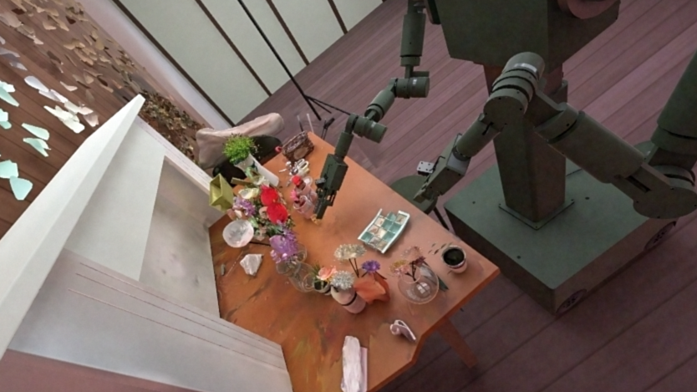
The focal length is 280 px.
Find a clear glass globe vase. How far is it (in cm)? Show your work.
Location: (419, 284)
Edge pixels: (401, 253), (430, 300)
Apparent size = √((430 − 401)² + (300 − 253)²) = 55 px
Physical size ≈ 13.2 cm
Depth = focal length × physical size ÷ apparent size = 280 × 13.2 ÷ 55 = 67.2 cm
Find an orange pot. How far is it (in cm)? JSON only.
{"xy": [373, 286], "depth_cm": 71.0}
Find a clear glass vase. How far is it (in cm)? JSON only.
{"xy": [302, 280], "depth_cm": 88.0}
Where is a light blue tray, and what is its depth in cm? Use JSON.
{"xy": [389, 235], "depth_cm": 89.5}
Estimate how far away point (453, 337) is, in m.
0.94
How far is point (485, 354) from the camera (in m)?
1.19
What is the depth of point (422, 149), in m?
2.12
